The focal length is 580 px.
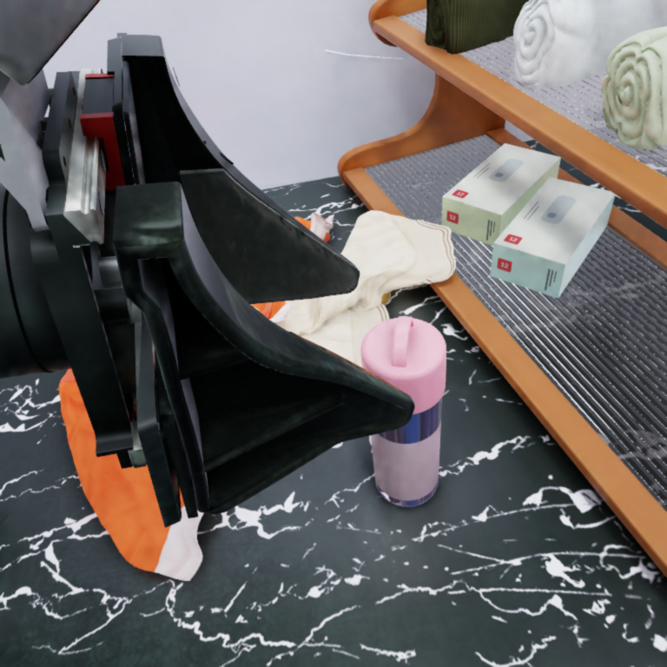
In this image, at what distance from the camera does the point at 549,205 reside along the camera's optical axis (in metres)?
0.469

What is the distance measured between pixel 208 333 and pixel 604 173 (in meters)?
0.249

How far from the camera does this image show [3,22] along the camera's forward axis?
101 mm

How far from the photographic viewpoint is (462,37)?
0.426 metres

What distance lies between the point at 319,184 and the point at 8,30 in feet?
1.792

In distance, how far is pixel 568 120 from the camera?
0.344 meters

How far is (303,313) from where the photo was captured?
477 millimetres

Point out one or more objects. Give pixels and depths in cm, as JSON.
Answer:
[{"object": "small pale green box", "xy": [547, 219], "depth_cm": 45.5}]

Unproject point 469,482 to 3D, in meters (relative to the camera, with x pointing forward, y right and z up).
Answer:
(0.361, 0.084, -0.092)

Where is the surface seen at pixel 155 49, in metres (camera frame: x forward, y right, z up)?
(0.180, -0.055, 0.087)

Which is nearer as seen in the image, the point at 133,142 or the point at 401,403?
the point at 133,142

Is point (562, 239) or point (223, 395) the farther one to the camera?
point (562, 239)

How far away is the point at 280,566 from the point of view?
33.5 cm

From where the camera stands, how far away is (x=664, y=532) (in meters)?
0.301

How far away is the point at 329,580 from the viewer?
326 mm

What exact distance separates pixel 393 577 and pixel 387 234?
0.904ft

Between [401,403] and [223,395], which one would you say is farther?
[401,403]
